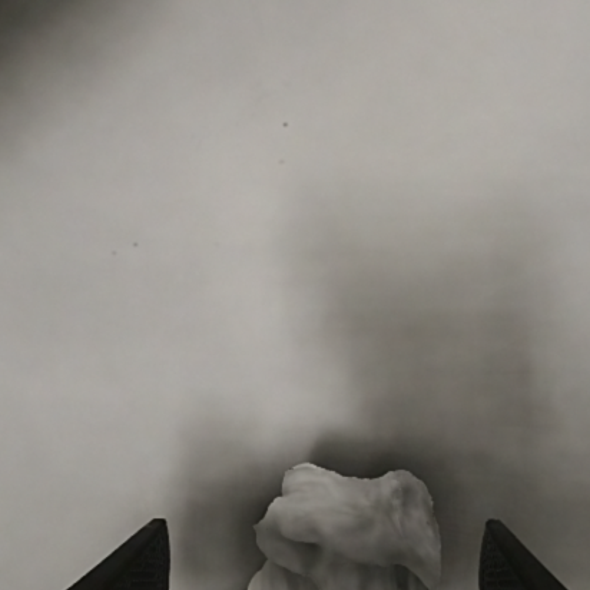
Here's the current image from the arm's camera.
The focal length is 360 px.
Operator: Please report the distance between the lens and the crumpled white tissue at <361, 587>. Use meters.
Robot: About 0.103 meters from the camera.
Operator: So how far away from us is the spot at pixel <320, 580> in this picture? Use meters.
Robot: Maybe 0.111 meters.
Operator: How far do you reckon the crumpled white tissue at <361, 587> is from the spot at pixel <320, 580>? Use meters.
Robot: Around 0.013 meters.
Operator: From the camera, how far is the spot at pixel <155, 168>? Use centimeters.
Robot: About 11.4 centimeters from the camera.
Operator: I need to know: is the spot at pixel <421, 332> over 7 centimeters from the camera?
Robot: yes
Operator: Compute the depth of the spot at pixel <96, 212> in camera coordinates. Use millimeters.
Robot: 119 millimeters from the camera.
